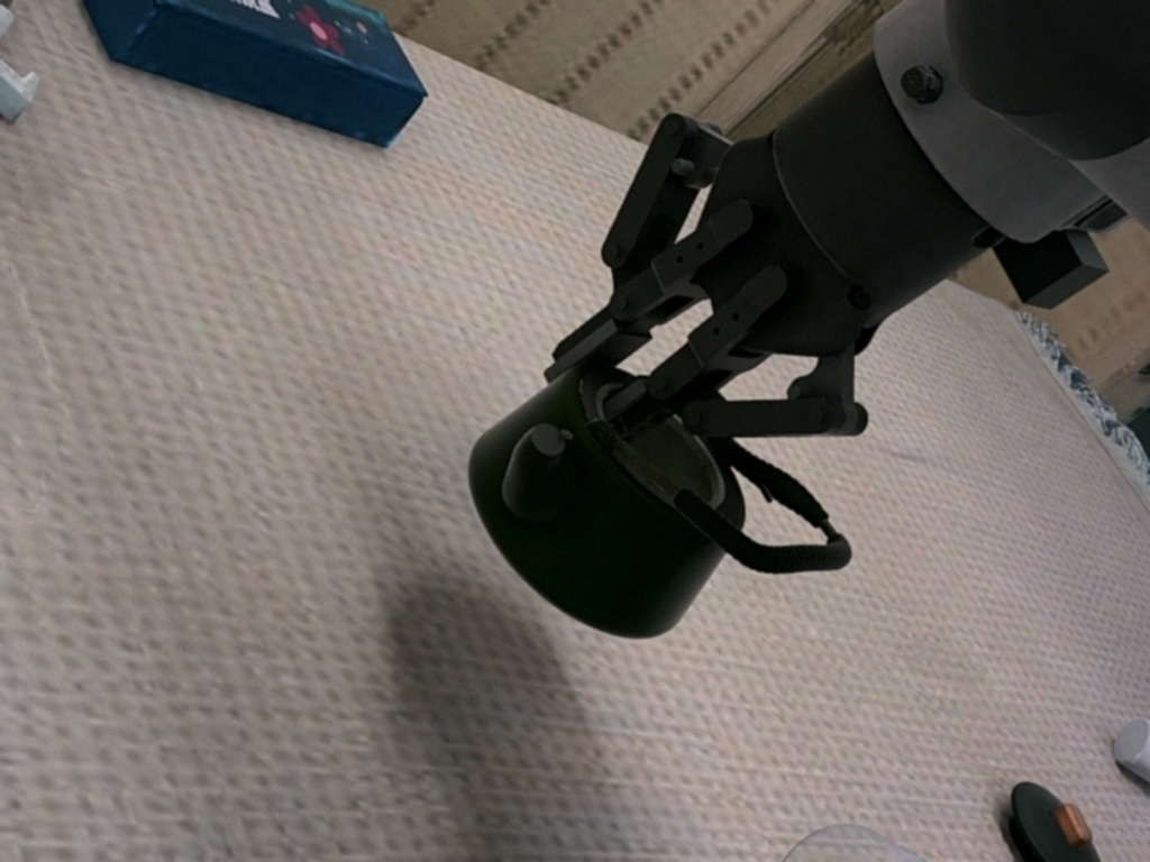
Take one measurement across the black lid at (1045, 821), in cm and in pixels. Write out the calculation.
Actual size: about 3.6 cm
Endpoints: (1008, 821), (1085, 821)
Apparent size = 1085 - 1008 = 77 px
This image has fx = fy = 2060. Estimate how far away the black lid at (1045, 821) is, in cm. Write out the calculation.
Distance = focal length * actual size / apparent size = 2060 * 3.6 / 77 = 96.3 cm
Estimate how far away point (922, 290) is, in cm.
67.6
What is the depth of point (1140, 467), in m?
1.524
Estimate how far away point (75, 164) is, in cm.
79.6
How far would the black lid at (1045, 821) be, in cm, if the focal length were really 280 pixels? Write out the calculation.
Distance = focal length * actual size / apparent size = 280 * 3.6 / 77 = 13.1 cm
